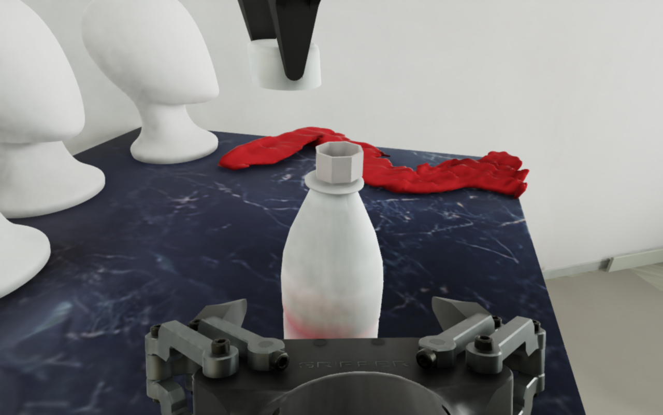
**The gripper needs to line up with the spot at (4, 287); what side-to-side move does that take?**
Probably 33 cm left.

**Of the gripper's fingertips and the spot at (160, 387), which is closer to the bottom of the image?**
The spot at (160, 387) is closer to the bottom edge than the gripper's fingertips.

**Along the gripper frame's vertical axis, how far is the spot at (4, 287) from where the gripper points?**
It's 4 cm down in the gripper's frame.

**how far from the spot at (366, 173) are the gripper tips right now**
The spot at (366, 173) is 43 cm away.

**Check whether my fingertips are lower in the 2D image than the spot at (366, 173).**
Yes.

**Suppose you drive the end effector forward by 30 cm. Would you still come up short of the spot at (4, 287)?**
No.

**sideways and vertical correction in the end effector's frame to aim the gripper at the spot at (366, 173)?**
You'd move 6 cm right and 8 cm up.

